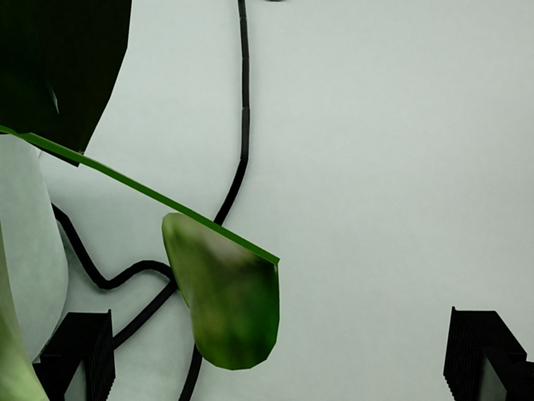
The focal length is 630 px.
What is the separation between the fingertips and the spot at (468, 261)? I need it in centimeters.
17.7
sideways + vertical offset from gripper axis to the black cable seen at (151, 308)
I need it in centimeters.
5.2 left, 6.0 down
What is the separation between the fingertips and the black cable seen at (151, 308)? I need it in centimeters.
14.4
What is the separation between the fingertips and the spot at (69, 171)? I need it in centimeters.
21.7
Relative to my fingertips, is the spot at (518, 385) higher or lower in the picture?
lower
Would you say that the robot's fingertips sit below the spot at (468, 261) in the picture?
yes
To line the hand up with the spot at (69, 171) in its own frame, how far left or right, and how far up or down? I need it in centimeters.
10.4 left, 1.9 down
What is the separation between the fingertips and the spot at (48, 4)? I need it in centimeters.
10.1
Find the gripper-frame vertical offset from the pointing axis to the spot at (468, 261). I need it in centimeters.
4.9 down
